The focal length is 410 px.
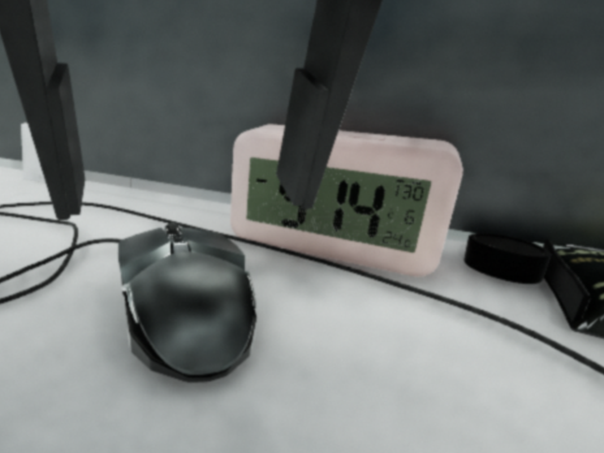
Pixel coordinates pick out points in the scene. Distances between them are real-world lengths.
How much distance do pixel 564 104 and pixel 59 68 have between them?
0.273 metres

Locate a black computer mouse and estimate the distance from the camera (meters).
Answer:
(177, 333), 0.154 meters

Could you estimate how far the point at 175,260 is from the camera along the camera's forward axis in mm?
181

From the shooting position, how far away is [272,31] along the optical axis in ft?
0.934

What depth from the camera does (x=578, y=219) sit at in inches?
11.62

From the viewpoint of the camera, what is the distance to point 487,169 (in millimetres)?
294

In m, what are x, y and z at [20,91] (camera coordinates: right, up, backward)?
(-0.072, 0.034, -0.090)

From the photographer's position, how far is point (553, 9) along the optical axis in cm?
25.9

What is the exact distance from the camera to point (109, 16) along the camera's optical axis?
29.8cm

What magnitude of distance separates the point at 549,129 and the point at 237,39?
205mm

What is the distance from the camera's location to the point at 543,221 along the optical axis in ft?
0.982

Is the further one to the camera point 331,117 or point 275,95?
point 275,95

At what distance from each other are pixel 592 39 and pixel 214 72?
0.224 meters

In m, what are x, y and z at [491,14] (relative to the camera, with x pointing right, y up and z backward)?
(0.099, 0.121, -0.264)

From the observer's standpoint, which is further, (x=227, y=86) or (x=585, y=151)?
(x=227, y=86)

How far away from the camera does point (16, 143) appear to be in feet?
1.169

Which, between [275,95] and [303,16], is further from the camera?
[275,95]

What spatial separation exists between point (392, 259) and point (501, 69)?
0.128 metres
